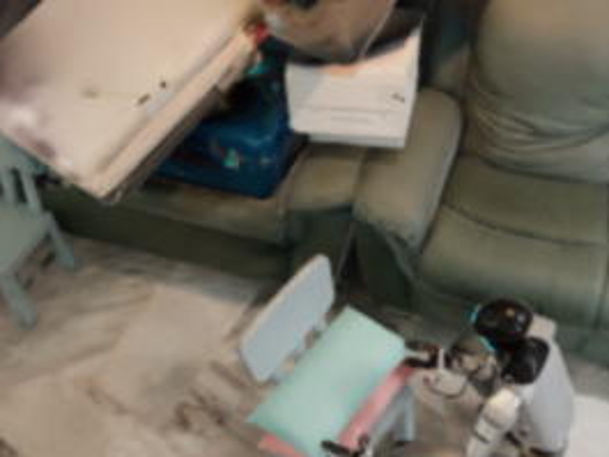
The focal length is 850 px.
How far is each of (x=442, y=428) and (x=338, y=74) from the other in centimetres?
116.7

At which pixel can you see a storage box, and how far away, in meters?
(375, 67), 2.490 meters

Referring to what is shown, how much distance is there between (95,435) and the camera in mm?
2747

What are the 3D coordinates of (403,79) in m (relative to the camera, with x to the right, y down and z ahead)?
(0.288, -0.435, 2.442)

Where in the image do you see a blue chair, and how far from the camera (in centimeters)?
(295, 313), 232.6 centimeters

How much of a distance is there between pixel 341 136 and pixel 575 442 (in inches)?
48.23

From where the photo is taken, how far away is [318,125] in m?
2.564

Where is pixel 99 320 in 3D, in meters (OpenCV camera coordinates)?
(-0.715, 0.322, 3.034)

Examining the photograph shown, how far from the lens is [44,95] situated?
242.2 cm

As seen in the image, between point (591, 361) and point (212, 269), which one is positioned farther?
point (212, 269)

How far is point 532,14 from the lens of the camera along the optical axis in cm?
262.6

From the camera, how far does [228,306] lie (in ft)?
9.992

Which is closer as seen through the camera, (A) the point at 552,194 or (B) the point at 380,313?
(A) the point at 552,194

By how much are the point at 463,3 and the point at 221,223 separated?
1078 mm

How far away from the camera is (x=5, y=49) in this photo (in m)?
2.536

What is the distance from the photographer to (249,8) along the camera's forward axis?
2.441m

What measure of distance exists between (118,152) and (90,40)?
35.2 centimetres

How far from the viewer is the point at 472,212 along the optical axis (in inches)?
106.10

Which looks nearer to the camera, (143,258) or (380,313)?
(380,313)
